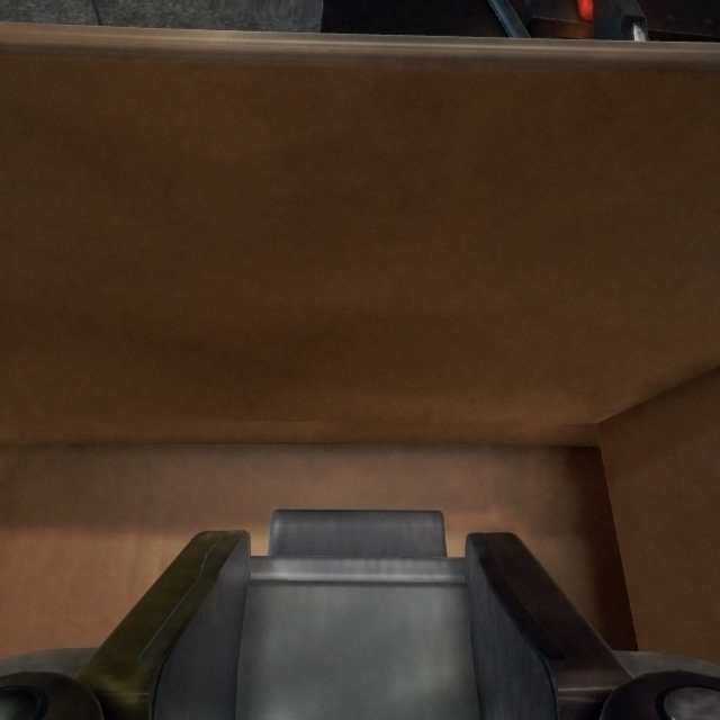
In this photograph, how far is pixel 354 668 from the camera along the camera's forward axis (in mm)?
74

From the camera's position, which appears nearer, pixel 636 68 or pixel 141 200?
pixel 636 68

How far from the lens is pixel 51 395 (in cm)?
21.5

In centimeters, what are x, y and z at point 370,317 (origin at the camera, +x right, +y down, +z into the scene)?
(0.3, -1.1, 16.5)

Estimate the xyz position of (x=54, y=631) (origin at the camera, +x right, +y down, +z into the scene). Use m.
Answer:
(-0.142, 0.126, 0.282)

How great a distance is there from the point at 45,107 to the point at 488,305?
108 mm

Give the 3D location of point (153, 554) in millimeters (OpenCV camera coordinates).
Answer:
(-101, 95, 297)

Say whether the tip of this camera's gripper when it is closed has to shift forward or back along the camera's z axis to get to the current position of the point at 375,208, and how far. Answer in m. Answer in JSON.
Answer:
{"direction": "forward", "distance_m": 0.040}

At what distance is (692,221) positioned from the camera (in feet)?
0.416

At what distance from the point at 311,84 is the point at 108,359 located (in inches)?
4.94

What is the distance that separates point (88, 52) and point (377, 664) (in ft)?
0.302

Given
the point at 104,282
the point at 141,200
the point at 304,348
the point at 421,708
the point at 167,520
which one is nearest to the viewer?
the point at 421,708

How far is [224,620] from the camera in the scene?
0.220 ft

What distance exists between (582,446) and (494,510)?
0.062 meters

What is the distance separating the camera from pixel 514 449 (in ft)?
1.079

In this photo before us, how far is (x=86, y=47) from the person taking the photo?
8.7 cm

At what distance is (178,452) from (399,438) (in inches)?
4.53

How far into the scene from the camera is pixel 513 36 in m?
0.389

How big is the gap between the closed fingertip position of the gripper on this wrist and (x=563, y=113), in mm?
82

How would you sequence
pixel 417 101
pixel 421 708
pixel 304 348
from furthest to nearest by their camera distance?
pixel 304 348 → pixel 417 101 → pixel 421 708

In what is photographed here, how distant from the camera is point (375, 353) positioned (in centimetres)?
18.7

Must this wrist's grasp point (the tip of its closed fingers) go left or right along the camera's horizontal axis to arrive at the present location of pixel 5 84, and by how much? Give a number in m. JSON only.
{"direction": "left", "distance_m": 0.053}

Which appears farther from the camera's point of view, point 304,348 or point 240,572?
point 304,348

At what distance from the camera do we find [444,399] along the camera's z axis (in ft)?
0.745

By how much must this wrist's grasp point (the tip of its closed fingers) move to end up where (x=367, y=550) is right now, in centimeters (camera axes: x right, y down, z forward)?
(0.2, -0.3, 1.2)

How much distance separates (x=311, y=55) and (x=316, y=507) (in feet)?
0.829

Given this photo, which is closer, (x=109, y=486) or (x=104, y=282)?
(x=104, y=282)
